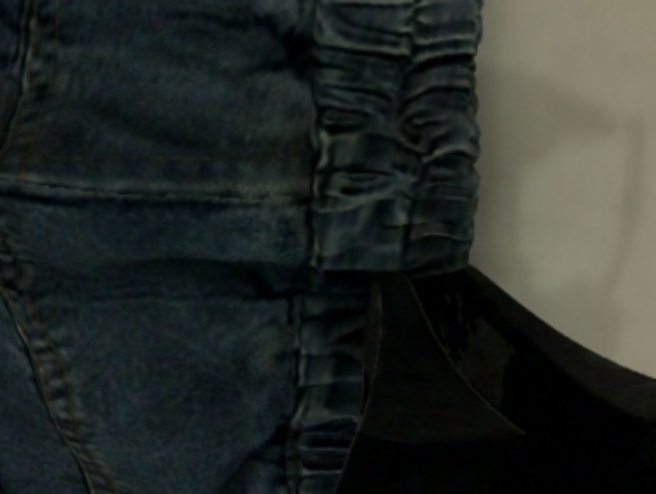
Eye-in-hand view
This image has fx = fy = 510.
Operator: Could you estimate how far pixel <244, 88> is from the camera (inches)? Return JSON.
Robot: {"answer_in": 3.7}
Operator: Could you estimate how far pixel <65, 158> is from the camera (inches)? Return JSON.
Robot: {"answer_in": 3.5}
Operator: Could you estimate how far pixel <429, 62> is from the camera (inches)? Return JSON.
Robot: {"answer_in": 4.1}
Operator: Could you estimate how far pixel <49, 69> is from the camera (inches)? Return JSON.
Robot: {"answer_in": 3.7}
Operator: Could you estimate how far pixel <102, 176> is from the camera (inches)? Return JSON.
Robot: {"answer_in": 3.6}
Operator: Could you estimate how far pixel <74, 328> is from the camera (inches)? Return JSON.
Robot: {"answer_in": 4.4}
